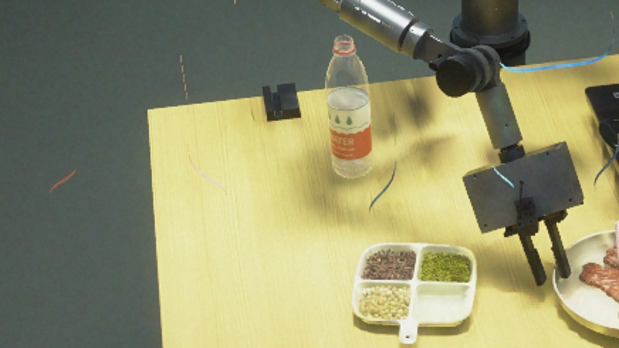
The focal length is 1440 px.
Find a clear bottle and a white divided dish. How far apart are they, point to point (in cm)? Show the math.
Clear bottle: pixel (354, 102), depth ~ 211.5 cm
White divided dish: pixel (433, 296), depth ~ 198.9 cm
Gap across the image ~ 30.5 cm
Depth gap = 211.5 - 198.9 = 12.6 cm
Total distance = sqrt(gap across the image**2 + depth gap**2) = sqrt(30.5**2 + 12.6**2) = 33.0 cm
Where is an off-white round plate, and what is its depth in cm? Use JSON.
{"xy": [598, 311], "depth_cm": 195.3}
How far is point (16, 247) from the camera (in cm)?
326.5
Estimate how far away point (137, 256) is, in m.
3.235
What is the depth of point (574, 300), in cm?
197.1
